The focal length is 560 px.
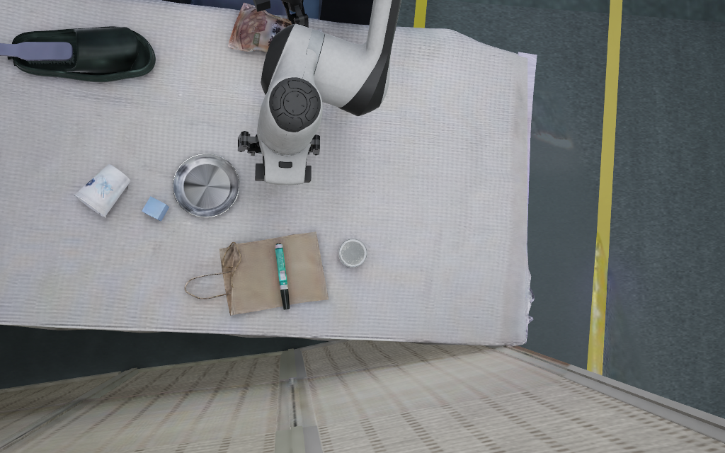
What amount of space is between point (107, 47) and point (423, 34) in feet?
2.242

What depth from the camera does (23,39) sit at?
3.811 feet

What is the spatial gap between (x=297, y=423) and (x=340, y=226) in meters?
0.468

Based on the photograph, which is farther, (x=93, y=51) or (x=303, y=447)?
(x=93, y=51)

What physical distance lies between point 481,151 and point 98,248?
0.853 metres

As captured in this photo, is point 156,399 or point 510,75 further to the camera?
point 510,75

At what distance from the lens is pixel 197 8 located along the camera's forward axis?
48.89 inches

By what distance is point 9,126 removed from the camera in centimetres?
115.6

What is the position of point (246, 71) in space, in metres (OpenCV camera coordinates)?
(-0.256, -0.342, 1.240)

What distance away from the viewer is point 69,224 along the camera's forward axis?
3.769ft

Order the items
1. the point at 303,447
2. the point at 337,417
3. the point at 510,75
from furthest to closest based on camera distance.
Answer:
the point at 510,75 → the point at 337,417 → the point at 303,447

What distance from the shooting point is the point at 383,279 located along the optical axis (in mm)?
1226

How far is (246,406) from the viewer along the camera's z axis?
107.4cm

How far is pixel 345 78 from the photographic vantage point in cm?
80.4

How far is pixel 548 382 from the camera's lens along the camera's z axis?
2.979ft

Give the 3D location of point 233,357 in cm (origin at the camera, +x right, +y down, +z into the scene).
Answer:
(-40.6, 41.5, 178.2)

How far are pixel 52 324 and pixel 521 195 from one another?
1033 millimetres
